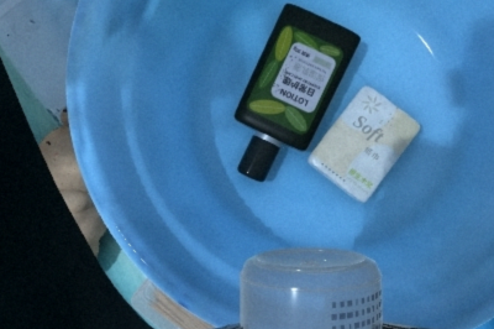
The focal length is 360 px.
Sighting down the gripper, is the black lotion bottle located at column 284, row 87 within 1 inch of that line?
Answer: no
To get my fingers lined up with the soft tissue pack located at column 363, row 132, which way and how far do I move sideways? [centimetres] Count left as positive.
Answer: -4.3
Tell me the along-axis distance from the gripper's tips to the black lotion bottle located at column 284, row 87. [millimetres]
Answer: 151
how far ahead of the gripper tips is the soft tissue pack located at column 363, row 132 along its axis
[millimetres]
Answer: 143
